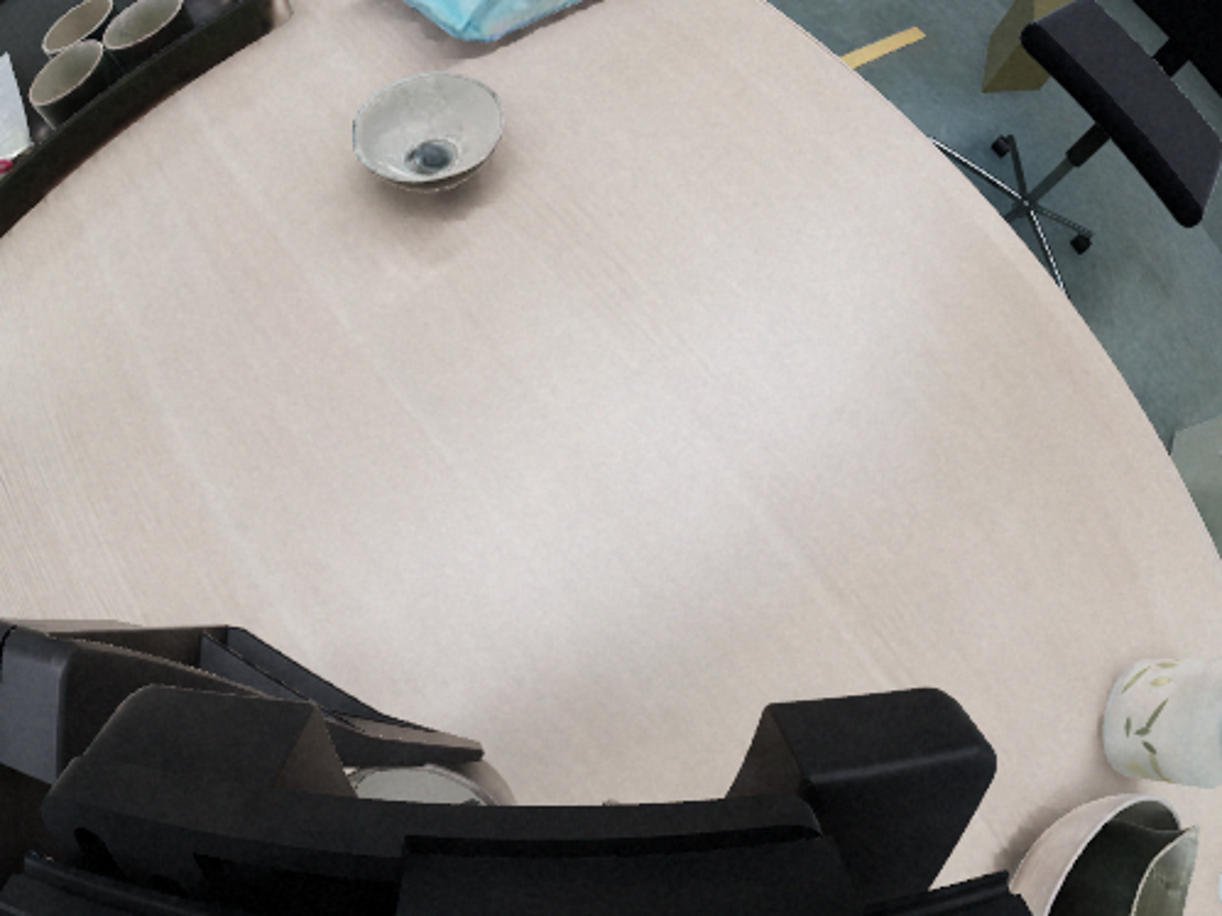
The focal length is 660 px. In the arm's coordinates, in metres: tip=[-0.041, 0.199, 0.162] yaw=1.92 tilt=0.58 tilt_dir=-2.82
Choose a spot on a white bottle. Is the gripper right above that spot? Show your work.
White bottle: at (1164, 704)
Spot straight below the gripper: (536, 742)
Gap right in the picture ≈ 0.308 m
Gap up in the picture ≈ -0.012 m, ignoring height (the point only appears above the landing spot because of the viewpoint)
Picture right, in the arm's axes = (cos(yaw), sin(yaw)) = (cos(1.92), sin(1.92)) = (-0.342, 0.940)
Picture up, in the arm's axes = (-sin(yaw), cos(yaw)) = (-0.940, -0.342)
Move = gap right * picture right + gap up * picture up = 0.308 * (-0.342, 0.940) + (-0.012) * (-0.940, -0.342) = (-0.094, 0.294) m
Target = tip + move = (-0.041, 0.199) + (-0.094, 0.294) = (-0.135, 0.493) m
Distance to move = sqrt((-0.094)^2 + 0.294^2) = 0.309 m
Lined up (within 0.02 m)? 0.309 >= 0.02, so no
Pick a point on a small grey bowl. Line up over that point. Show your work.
Small grey bowl: at (454, 121)
Spot straight below the gripper: (536, 742)
Gap right in the picture ≈ -0.044 m
Gap up in the picture ≈ 0.288 m
Picture right, in the arm's axes = (cos(yaw), sin(yaw)) = (cos(1.92), sin(1.92)) = (-0.342, 0.940)
Picture up, in the arm's axes = (-sin(yaw), cos(yaw)) = (-0.940, -0.342)
Move = gap right * picture right + gap up * picture up = -0.044 * (-0.342, 0.940) + 0.288 * (-0.940, -0.342) = (-0.256, -0.140) m
Target = tip + move = (-0.041, 0.199) + (-0.256, -0.140) = (-0.297, 0.059) m
Distance to move = sqrt((-0.256)^2 + (-0.140)^2) = 0.292 m
Lined up already (within 0.02 m)? 0.292 >= 0.02, so no
